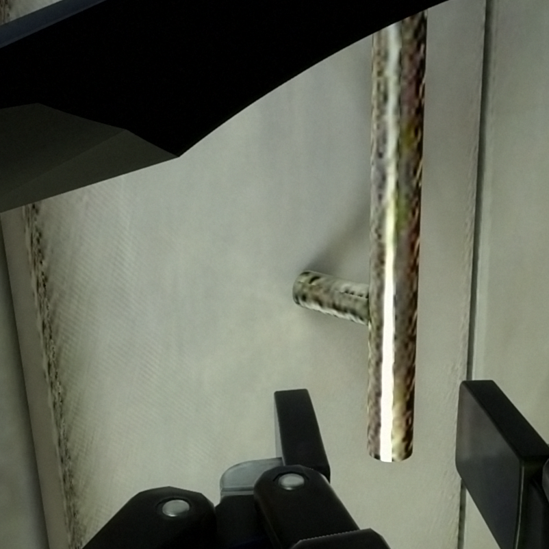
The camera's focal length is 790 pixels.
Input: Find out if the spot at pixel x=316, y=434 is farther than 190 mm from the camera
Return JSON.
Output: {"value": false}
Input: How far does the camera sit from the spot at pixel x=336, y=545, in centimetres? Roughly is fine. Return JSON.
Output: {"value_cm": 10}
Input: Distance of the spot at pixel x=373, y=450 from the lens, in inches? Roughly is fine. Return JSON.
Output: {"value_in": 8}
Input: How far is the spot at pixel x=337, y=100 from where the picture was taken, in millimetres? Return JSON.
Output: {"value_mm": 209}
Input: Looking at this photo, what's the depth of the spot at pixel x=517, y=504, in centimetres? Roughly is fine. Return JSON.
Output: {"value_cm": 14}
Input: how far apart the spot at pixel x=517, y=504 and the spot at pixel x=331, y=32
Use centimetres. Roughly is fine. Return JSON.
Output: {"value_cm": 13}
